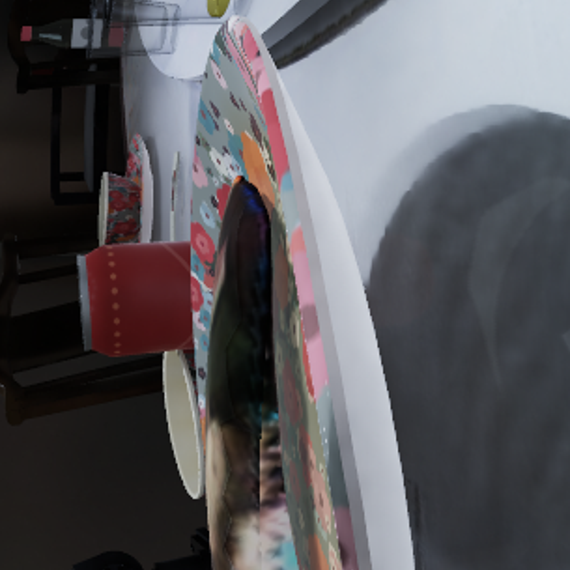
the floral plate located at column 333, row 425 distance from viewpoint = 2.0 inches
the chair located at column 45, row 326 observed depth = 40.0 inches
estimated 3D distance, the chair located at column 45, row 326 to the floral plate located at column 333, row 425 = 41.7 inches
Distance (pixel column 236, row 326, pixel column 227, row 178) = 2.7 inches
